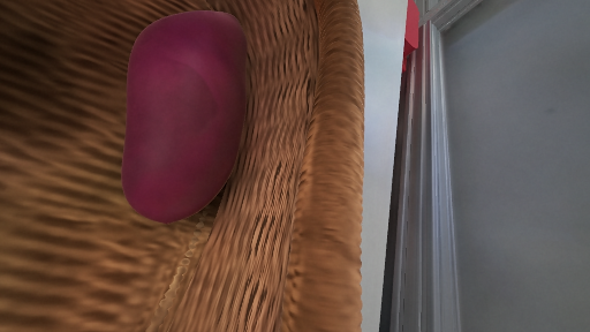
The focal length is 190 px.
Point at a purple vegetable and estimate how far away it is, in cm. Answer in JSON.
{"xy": [196, 130], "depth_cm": 6.6}
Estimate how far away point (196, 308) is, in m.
0.074
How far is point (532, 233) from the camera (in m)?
0.246
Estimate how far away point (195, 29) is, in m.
0.075
